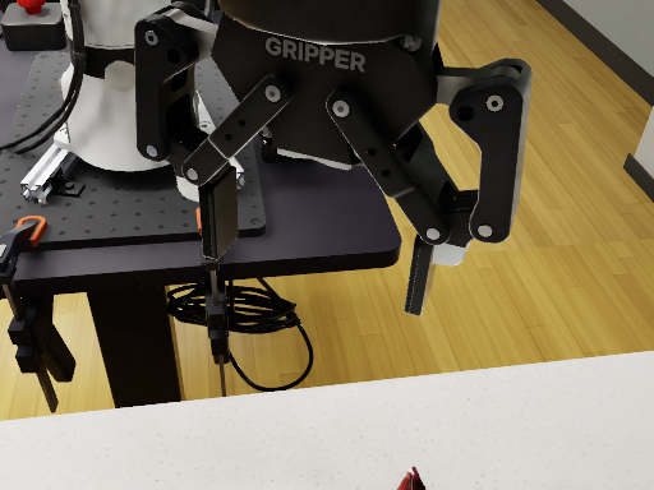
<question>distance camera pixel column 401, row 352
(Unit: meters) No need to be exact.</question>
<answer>approx. 1.8 metres</answer>
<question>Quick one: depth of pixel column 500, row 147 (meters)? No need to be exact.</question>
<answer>approx. 0.2 metres</answer>
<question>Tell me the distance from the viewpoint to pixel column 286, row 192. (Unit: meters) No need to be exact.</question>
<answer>approx. 0.8 metres</answer>
